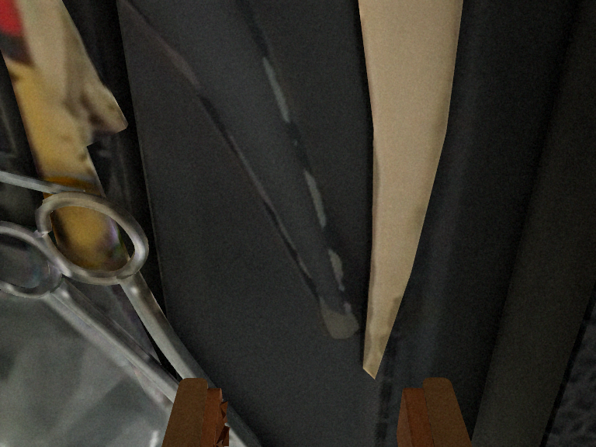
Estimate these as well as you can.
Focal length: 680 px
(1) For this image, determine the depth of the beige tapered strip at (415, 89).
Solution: 12.7 centimeters from the camera.
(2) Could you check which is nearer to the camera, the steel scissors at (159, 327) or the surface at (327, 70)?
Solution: It's the surface at (327, 70).
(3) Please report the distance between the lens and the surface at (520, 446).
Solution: 15.1 centimeters from the camera.
